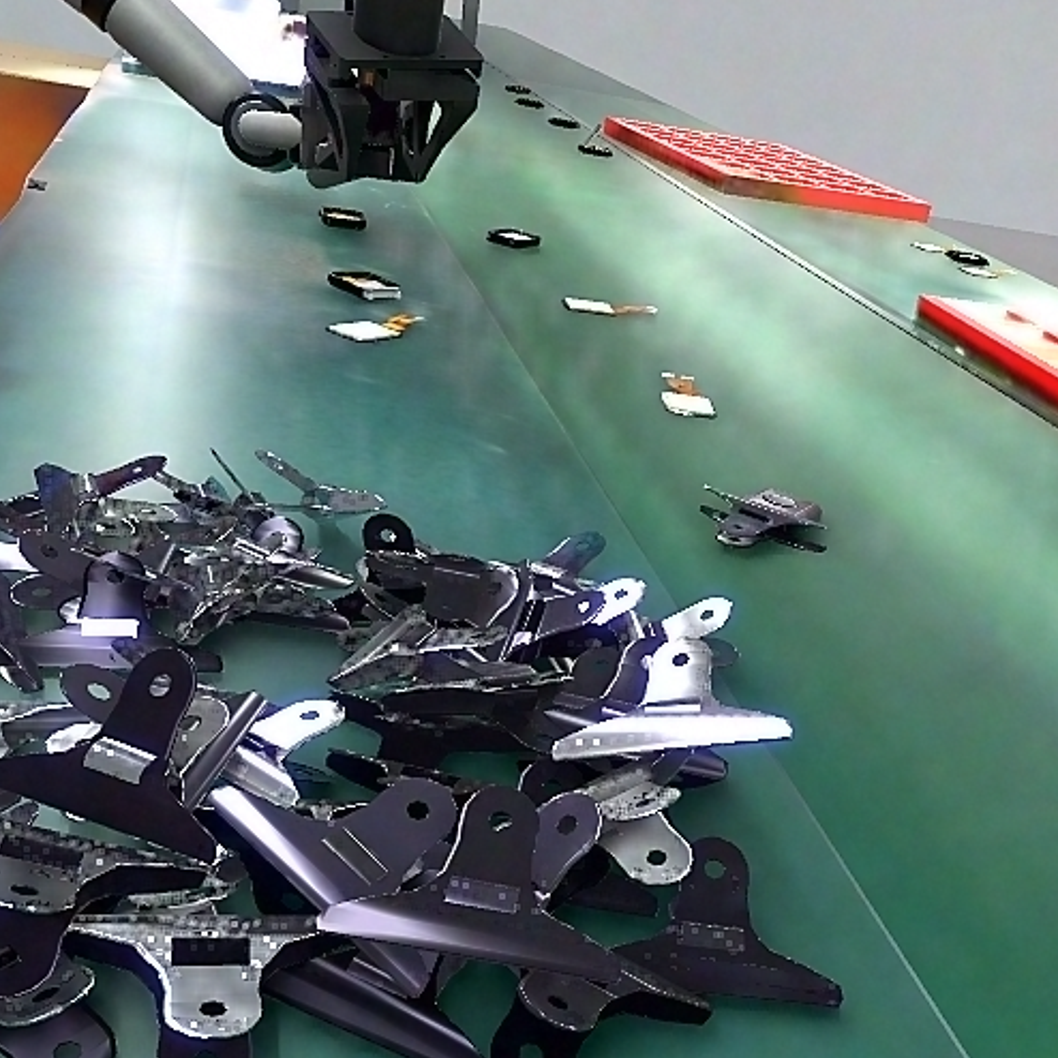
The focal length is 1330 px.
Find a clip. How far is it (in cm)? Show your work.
Location: (144, 748)
Opposite edges: (99, 824), (164, 647)
Size in the image = √((164 - 99)² + (824 - 647)²) = 189 px
Physical size ≈ 4.7 cm
Distance from the camera = focal length × physical size / size in the image = 1330 × 4.7 / 189 = 33.1 cm
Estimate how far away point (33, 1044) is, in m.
0.297
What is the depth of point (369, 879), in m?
0.329
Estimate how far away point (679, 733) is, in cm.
39.4
